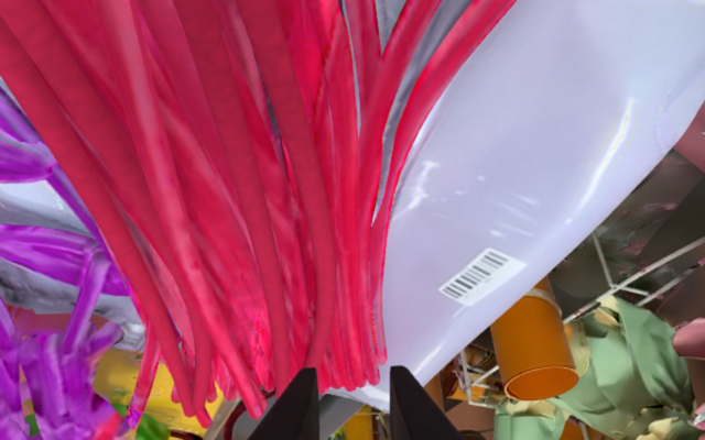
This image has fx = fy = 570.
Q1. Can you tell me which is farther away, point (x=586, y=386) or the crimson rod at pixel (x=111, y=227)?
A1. Point (x=586, y=386).

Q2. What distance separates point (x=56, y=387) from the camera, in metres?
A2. 0.251 m.

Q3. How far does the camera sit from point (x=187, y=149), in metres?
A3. 0.146 m.

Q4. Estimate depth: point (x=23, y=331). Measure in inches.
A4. 10.5 in.

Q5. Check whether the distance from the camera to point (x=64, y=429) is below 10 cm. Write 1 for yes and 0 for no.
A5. 0

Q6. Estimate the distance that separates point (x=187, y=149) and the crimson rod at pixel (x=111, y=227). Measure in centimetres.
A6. 4.4 cm.

